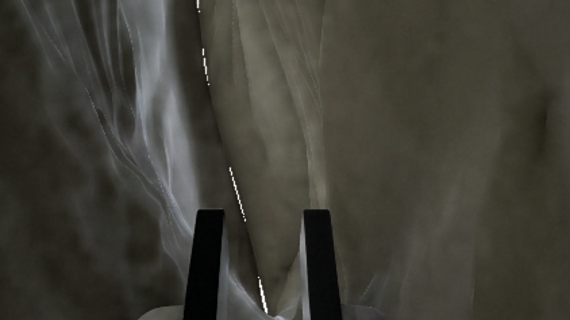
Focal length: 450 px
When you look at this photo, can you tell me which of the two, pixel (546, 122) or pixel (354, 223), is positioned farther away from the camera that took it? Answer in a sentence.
Pixel (354, 223) lies farther out.

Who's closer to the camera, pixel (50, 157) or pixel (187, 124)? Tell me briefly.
Going with pixel (50, 157).

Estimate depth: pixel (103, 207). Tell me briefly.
About 13.6 centimeters.

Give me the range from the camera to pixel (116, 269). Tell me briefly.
Around 11.9 centimeters.

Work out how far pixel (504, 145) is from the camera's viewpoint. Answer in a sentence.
It's roughly 6.6 centimeters from the lens.

